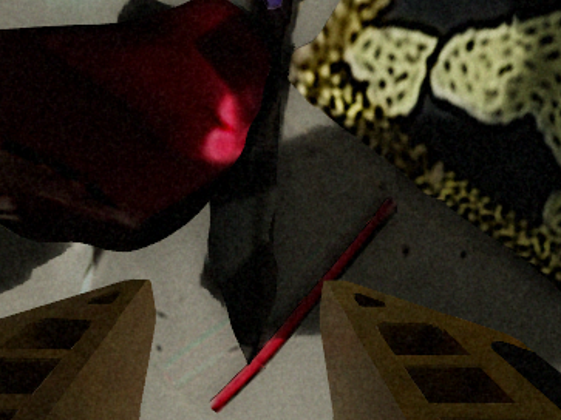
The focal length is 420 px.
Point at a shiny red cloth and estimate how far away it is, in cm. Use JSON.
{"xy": [169, 125], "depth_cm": 10.4}
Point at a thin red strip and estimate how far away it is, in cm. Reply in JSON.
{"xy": [380, 220], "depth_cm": 12.7}
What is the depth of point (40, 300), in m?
0.134
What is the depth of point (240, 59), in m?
0.109
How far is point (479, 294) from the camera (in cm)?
13.3
